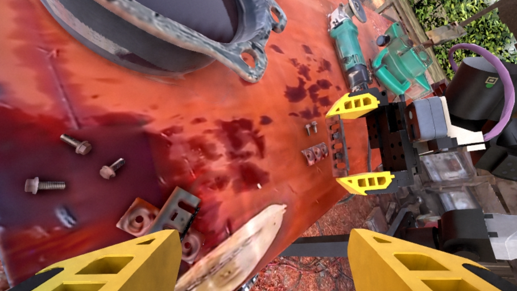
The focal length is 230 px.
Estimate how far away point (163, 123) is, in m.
0.252
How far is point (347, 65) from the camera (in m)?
0.604
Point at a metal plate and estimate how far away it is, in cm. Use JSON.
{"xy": [150, 211], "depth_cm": 21.2}
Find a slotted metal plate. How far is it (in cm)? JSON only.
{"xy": [332, 134], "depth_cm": 30.9}
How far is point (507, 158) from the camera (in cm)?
27.3
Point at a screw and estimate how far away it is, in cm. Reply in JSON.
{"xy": [34, 185], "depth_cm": 16.3}
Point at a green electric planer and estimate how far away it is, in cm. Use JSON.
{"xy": [391, 65], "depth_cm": 79.9}
